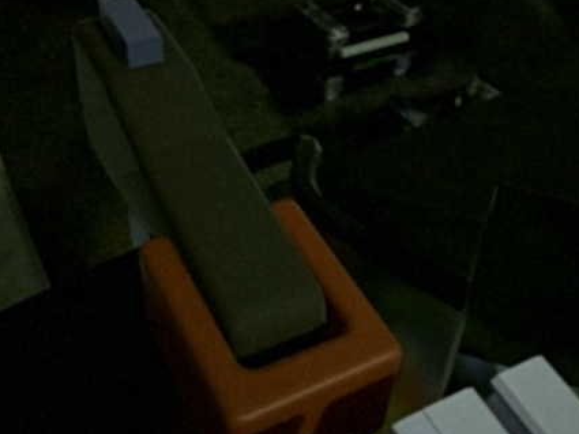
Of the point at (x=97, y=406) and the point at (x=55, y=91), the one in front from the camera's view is the point at (x=97, y=406).
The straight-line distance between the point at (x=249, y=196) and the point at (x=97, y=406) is 5 centimeters.
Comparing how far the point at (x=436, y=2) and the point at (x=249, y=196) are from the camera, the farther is the point at (x=436, y=2).
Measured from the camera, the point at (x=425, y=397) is 14 centimeters away.
